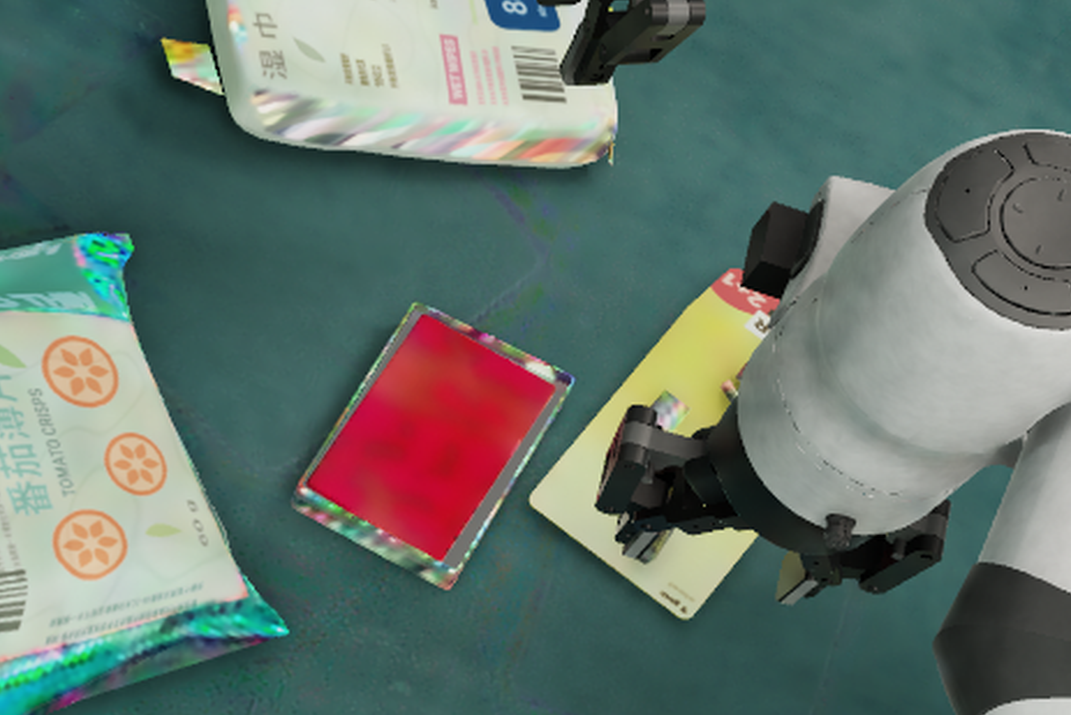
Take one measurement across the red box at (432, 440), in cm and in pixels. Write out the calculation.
Physical span: about 8.1 cm
Edge pixels: (354, 393), (510, 488)
Apparent span = sqrt((510 - 354)^2 + (488 - 393)^2) = 183 px
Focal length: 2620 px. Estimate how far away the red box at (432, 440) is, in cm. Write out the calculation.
Depth = focal length * physical span / apparent span = 2620 * 8.1 / 183 = 116.0 cm
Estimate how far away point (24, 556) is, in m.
1.06
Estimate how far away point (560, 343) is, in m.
1.24
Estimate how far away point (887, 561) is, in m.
1.06
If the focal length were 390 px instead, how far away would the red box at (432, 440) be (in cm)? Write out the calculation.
Depth = focal length * physical span / apparent span = 390 * 8.1 / 183 = 17.3 cm
